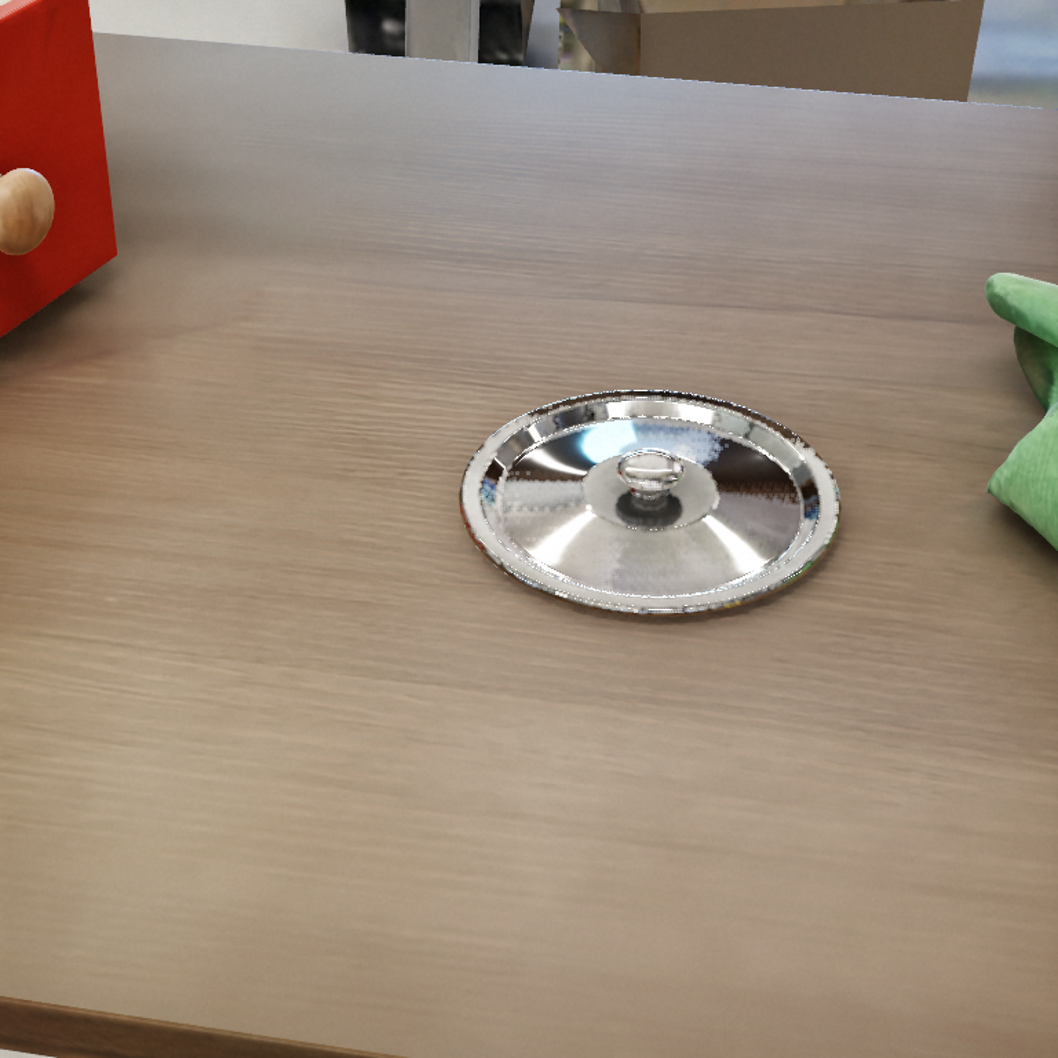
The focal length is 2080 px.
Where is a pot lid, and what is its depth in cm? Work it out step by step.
Location: (750, 521)
Edges: (459, 503), (839, 503)
Size in pixels = 839 - 459 = 380 px
Real size ≈ 9.8 cm
Distance from the camera = focal length * real size / size in pixels = 2080 * 9.8 / 380 = 53.6 cm
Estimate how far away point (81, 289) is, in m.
0.630
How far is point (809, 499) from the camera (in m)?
0.539
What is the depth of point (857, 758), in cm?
46.4
